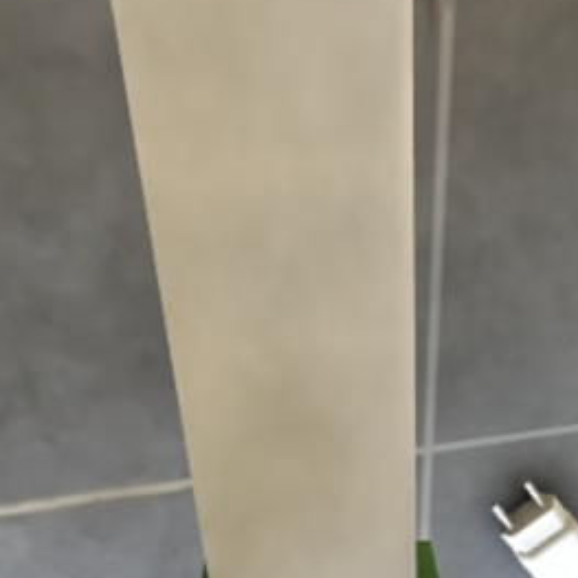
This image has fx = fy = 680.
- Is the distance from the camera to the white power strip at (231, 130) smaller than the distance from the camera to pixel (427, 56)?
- Yes.
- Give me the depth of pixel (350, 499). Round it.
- Approx. 10 centimeters.
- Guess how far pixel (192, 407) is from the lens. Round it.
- Approx. 10 centimeters.
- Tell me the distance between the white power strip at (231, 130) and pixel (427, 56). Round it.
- Approx. 17 centimeters.
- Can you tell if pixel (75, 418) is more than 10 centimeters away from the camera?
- Yes.
